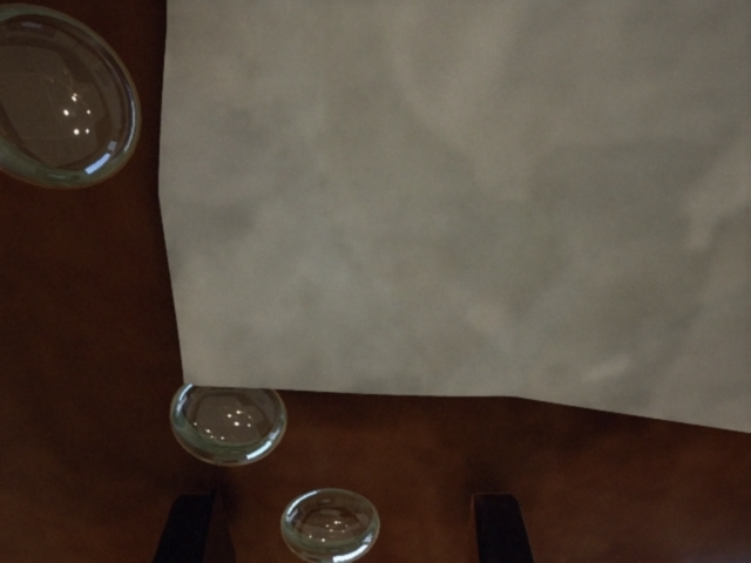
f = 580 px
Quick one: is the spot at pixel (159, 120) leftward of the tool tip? yes
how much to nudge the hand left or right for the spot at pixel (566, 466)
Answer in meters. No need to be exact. right: 0.04
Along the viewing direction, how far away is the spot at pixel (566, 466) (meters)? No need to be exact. 0.10
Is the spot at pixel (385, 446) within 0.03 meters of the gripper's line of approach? yes
